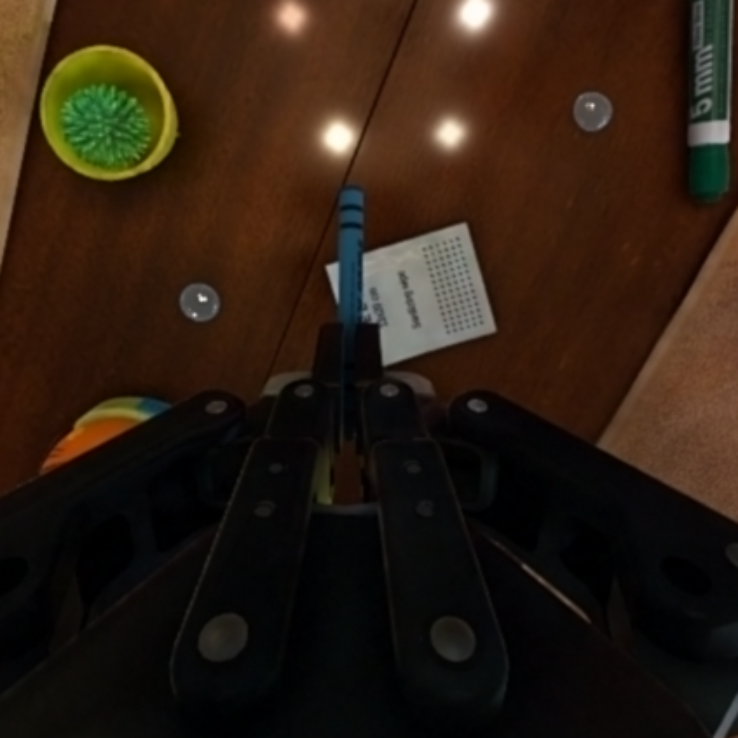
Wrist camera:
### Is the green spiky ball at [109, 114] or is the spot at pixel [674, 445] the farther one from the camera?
The spot at pixel [674, 445].

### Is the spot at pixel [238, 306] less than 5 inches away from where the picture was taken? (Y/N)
N.

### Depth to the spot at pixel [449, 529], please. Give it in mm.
76 millimetres.

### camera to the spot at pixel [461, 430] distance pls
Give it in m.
0.107 metres.

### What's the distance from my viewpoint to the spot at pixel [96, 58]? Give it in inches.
8.0 inches.

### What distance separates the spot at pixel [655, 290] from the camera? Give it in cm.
28.0 centimetres.

